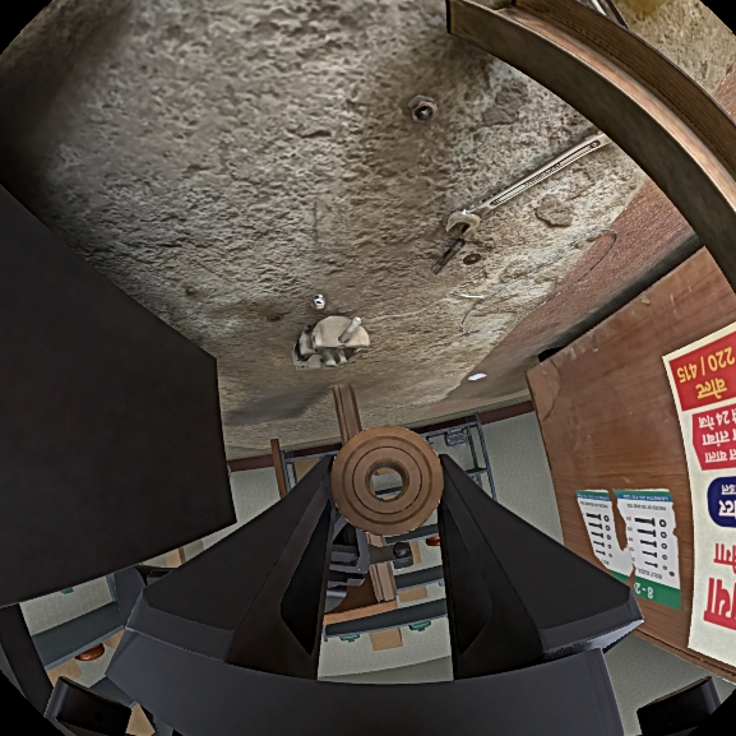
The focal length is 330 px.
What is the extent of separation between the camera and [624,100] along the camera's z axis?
0.212 ft

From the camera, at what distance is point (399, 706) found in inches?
0.98

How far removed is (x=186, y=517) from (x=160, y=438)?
76 millimetres

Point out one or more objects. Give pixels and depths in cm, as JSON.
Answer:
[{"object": "silver combination wrench", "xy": [552, 165], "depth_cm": 21.4}, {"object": "long brown channel bar", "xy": [547, 41], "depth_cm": 6.8}, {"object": "brown round spacer", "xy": [408, 459], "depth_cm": 9.4}, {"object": "grey notched open casing", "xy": [315, 336], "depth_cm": 43.5}]

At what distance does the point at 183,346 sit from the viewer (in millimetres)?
316

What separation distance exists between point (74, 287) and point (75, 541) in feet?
0.518

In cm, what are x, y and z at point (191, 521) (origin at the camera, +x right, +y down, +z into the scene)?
(-16.2, 14.1, 25.6)

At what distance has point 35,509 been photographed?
0.323 feet

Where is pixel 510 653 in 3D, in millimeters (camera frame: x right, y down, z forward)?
(23, 46, 37)

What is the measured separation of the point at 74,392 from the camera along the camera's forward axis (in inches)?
5.96

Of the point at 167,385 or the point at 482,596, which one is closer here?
the point at 482,596

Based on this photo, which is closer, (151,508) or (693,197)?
(693,197)

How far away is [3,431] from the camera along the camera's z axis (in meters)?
0.090

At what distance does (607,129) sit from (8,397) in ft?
0.966

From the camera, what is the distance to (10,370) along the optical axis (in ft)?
0.331

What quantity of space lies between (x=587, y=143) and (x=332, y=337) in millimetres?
371

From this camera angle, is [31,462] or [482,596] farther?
[31,462]

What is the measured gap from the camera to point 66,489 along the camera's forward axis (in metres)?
0.127
